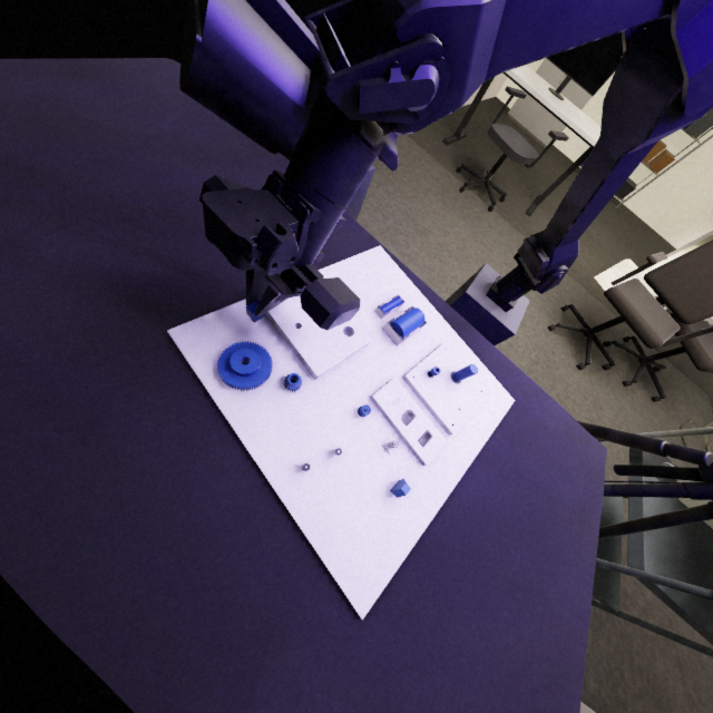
Input: The large blue cylinder at (x=411, y=319) from the white task board at (x=438, y=423), distance? Roughly is fine. Spell it out.
Output: seven inches
Input: From the camera's point of view, which is nearer: the white task board at (x=438, y=423) or the light stand at (x=608, y=491)?
Output: the white task board
Input: How far is the large blue cylinder at (x=411, y=319) from me, looking through this camera? Roughly is fine. Spell it out.
Output: fifteen inches
Input: How far does pixel (x=355, y=508) lie from the point of view of this shot? Roughly is fine. Spell it out.
Output: eleven inches
Input: Pixel (x=270, y=409) vs pixel (x=562, y=462): is the first one nearer the camera?
Output: yep
